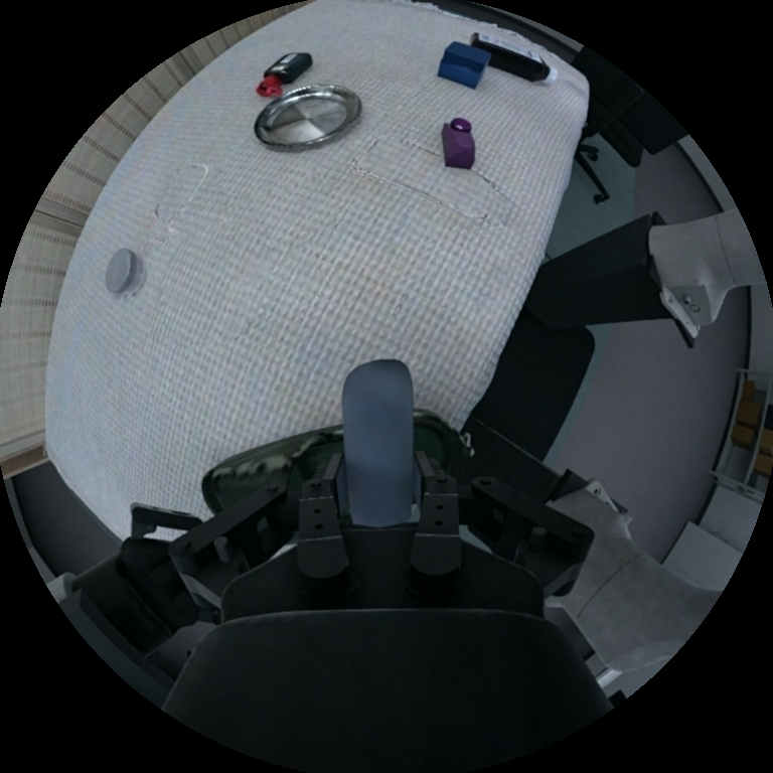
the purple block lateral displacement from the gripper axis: 8 cm right
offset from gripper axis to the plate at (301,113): 11 cm left and 40 cm up
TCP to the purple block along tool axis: 8 cm
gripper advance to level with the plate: 12 cm
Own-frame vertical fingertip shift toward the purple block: up
